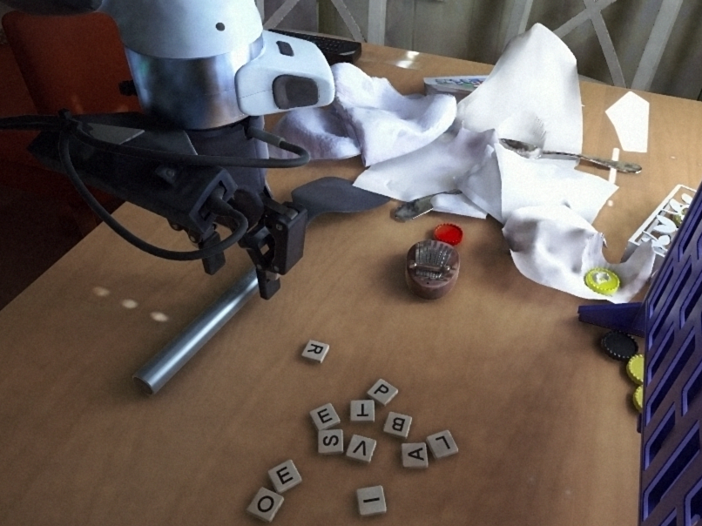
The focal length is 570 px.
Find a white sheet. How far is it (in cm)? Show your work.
Position in the image: (518, 187)
Edges: (457, 175), (601, 207)
Apparent size = √((601 - 457)² + (207 - 175)²) = 148 px
True size ≈ 16.7 cm
Depth = focal length × true size / apparent size = 570 × 16.7 / 148 = 64.3 cm
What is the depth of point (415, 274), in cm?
54.0
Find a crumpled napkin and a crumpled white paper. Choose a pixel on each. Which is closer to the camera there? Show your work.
Crumpled napkin: pixel (563, 248), depth ≈ 56.5 cm
Crumpled white paper: pixel (543, 63), depth ≈ 71.2 cm
Compare the depths: 56.5 < 71.2
Answer: crumpled napkin
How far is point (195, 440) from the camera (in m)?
0.429
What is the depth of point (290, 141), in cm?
69.0
